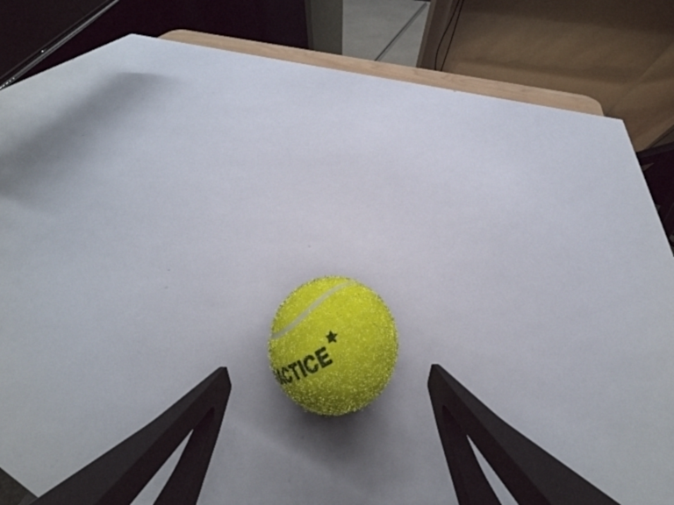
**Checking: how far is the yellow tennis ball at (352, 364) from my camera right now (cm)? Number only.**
9.6

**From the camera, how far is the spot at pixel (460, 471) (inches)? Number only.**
3.2

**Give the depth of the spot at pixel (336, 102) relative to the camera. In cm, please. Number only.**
31.8

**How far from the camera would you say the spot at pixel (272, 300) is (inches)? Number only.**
6.8

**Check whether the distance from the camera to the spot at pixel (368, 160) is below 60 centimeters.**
Yes.

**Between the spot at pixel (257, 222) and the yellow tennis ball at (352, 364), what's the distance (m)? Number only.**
0.156

